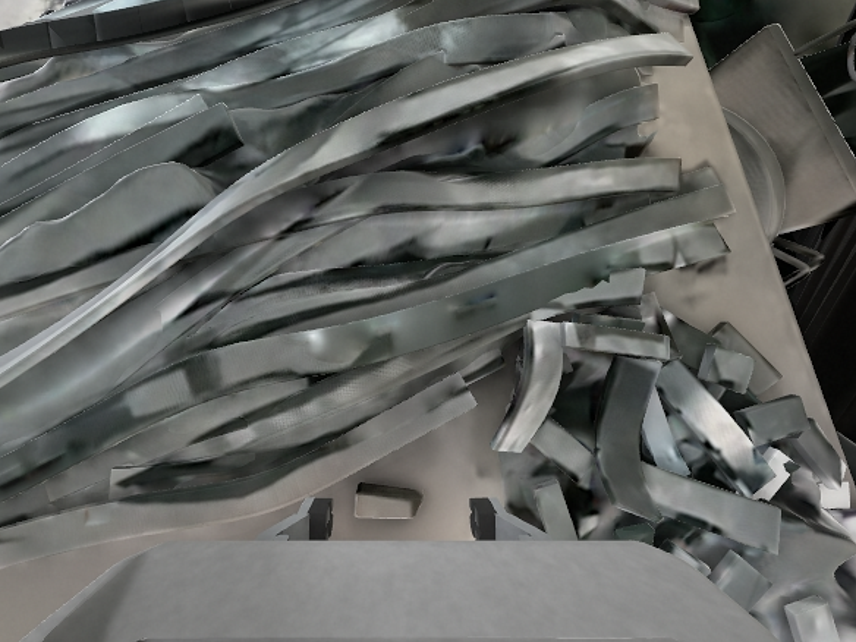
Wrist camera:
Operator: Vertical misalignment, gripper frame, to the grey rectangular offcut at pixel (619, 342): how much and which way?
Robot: 9.0 cm up
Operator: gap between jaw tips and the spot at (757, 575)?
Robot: 29.2 cm
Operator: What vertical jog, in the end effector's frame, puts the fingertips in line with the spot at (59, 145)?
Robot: 23.8 cm up
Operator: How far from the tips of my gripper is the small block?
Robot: 10.6 cm
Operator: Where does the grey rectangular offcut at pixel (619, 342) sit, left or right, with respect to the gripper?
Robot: right
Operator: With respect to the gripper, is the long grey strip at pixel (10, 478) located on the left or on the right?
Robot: left
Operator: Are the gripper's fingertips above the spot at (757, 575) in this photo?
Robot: yes
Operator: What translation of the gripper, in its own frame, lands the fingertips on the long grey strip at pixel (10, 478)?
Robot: 28.8 cm left, 1.0 cm down, 5.7 cm forward
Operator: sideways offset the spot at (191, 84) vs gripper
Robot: 16.8 cm left
